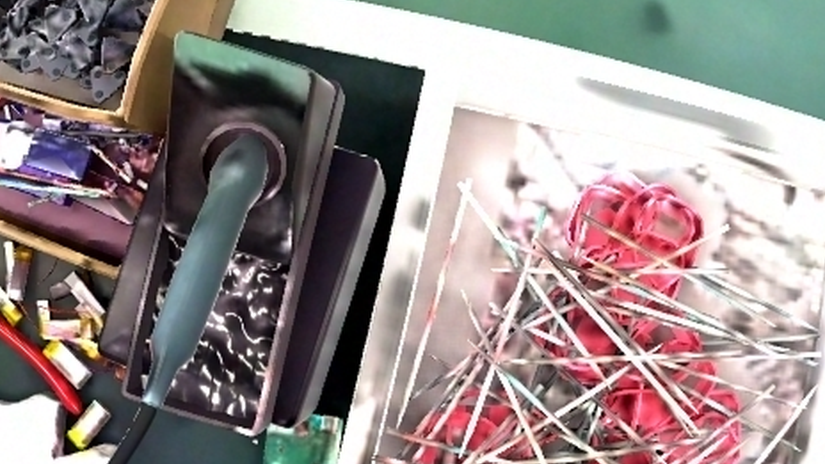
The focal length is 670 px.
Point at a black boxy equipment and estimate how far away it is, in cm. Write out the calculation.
Location: (331, 285)
Endpoints: (299, 422), (362, 154)
Apparent span = sqrt((362 - 299)**2 + (422 - 154)**2) = 275 px
Actual span ~ 13.3 cm
Distance from the camera = focal length * actual span / apparent span = 670 * 13.3 / 275 = 32.4 cm
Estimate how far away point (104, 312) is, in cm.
38.9
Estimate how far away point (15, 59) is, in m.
0.34
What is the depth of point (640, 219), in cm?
36.1
